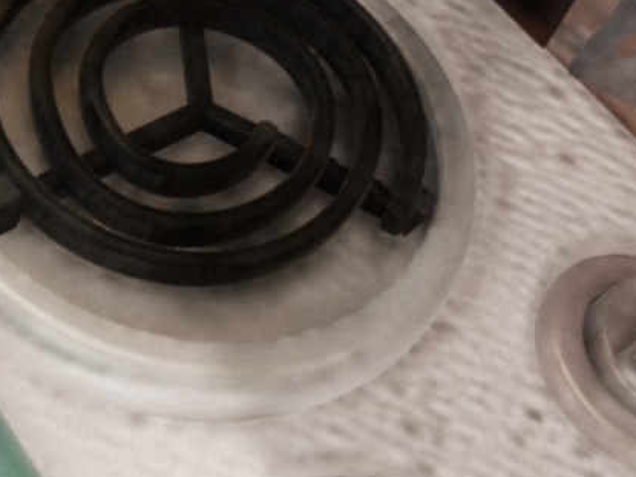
the spot at <249, 448> distance to camera (centimeters):
22
which farther the spot at <531, 51> or the spot at <32, 72>:
spot at <531, 51>
Euclidean the spot at <511, 445>–the spot at <529, 263> (centimeters):
5
distance camera to the spot at <466, 390> (centimeters):
24
distance camera to the spot at <529, 263> (centimeters):
26
